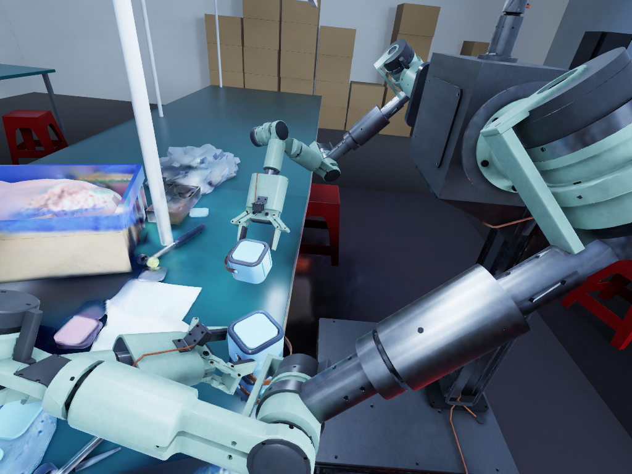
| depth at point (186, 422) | 29.9 cm |
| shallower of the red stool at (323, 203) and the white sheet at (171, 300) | The white sheet |
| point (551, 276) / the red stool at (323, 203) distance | 177.9 cm |
